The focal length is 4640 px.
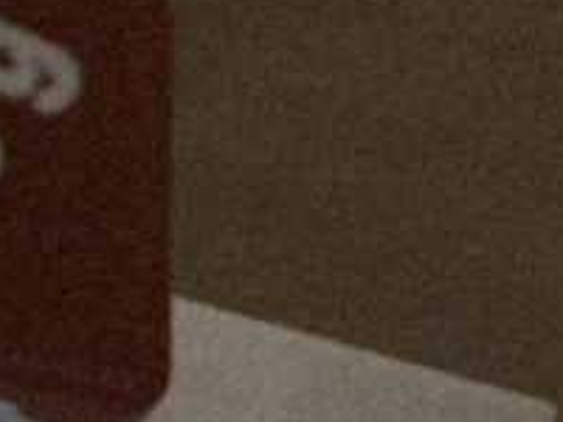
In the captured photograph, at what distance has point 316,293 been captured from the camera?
183.8cm

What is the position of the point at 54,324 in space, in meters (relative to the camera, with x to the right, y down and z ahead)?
(-0.046, 0.023, 0.936)

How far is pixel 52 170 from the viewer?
944 millimetres

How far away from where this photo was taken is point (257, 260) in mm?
1841

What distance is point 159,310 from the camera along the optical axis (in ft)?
3.079

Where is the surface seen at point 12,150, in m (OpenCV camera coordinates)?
(-0.055, -0.012, 0.945)

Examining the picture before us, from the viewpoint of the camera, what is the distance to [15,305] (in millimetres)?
937

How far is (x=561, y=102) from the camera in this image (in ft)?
6.084

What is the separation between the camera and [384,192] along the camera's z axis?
184.7 cm

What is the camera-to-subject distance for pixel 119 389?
3.073ft

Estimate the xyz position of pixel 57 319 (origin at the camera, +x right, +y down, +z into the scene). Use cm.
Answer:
(-4.5, 2.2, 93.6)

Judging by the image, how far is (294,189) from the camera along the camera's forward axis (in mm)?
1848
